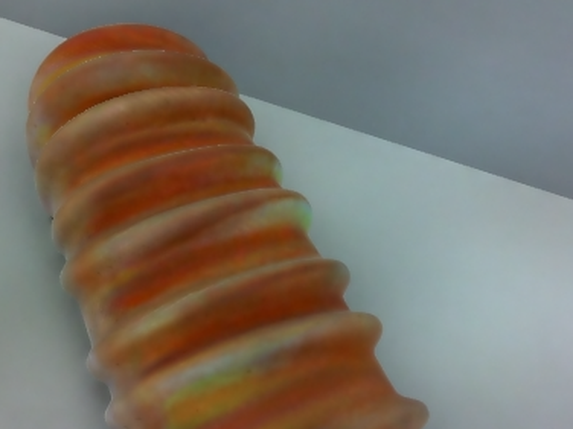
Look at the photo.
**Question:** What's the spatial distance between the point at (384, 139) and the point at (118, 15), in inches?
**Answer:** 4.2 inches

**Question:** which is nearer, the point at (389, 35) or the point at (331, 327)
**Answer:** the point at (331, 327)

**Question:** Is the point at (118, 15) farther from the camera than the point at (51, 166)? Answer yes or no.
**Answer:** yes

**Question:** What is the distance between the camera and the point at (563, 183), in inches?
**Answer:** 9.6 inches

